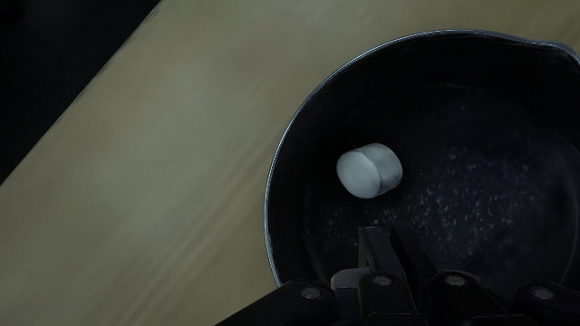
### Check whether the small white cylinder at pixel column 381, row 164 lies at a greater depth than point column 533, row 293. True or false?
True

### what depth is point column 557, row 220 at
About 27.2 cm

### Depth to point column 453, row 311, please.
About 10.8 cm

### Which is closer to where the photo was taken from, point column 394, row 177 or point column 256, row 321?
Point column 256, row 321

